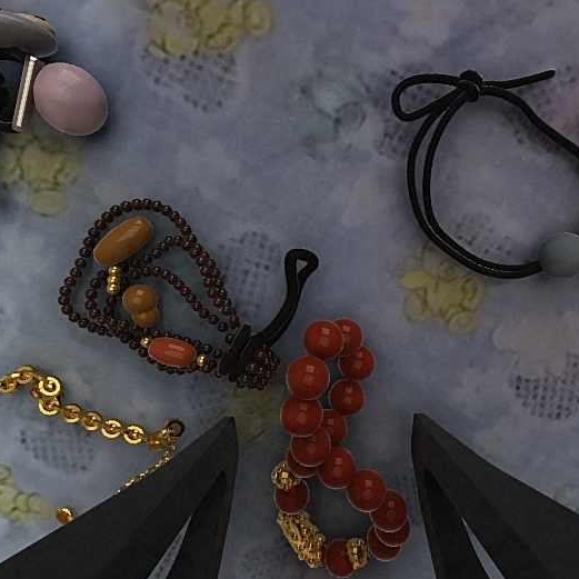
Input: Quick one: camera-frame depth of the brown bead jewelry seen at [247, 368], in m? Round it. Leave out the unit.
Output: 0.10
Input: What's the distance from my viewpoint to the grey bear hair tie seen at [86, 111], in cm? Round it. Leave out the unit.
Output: 10
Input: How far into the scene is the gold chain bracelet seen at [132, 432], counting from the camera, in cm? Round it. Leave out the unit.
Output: 12
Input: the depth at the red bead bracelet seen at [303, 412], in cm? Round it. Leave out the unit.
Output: 9
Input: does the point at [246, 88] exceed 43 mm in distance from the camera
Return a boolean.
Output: true
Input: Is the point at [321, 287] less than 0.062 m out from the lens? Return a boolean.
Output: false
